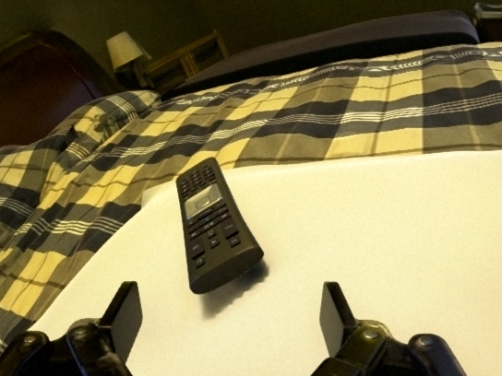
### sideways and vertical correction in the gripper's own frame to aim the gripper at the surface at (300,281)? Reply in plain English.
The alignment correction needed for the surface at (300,281) in the end effector's frame is 1.6 in right and 0.8 in down.

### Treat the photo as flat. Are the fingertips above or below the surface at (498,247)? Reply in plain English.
The fingertips appear below the surface at (498,247) in the photo.

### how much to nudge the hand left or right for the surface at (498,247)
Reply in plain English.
Just about 6.0 in right.

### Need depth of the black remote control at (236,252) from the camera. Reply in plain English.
It's roughly 8.9 in from the lens.

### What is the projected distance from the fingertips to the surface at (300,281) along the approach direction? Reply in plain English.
Around 1.8 in to go.

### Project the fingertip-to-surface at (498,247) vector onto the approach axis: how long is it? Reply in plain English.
0.6 in or so.

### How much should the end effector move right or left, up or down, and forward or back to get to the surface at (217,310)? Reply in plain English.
Move 0.5 in left, 1.9 in down and 2.3 in forward.

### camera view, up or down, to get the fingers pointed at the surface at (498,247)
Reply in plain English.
Up, in its own frame.

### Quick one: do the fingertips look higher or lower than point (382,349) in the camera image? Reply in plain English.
The fingertips are higher in the camera image.

